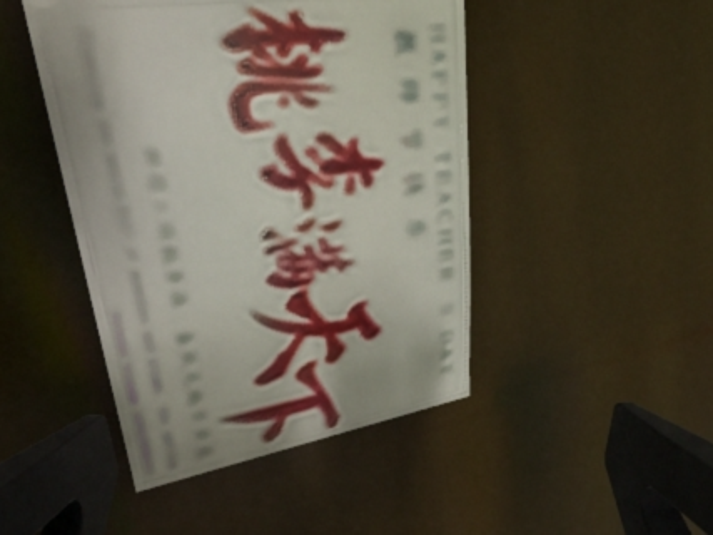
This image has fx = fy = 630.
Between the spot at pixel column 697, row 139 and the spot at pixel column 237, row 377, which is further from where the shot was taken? The spot at pixel column 697, row 139.
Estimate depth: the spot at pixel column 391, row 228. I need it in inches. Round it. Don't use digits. Six inches.
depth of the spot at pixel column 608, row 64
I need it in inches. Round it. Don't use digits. Seven inches.
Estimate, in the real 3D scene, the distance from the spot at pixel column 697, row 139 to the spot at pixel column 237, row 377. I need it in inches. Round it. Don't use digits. Six inches.
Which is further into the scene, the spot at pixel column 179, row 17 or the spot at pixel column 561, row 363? The spot at pixel column 561, row 363.
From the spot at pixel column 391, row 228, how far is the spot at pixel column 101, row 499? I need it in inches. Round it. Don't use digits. Three inches.
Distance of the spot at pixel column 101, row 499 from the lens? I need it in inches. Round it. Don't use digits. Four inches.
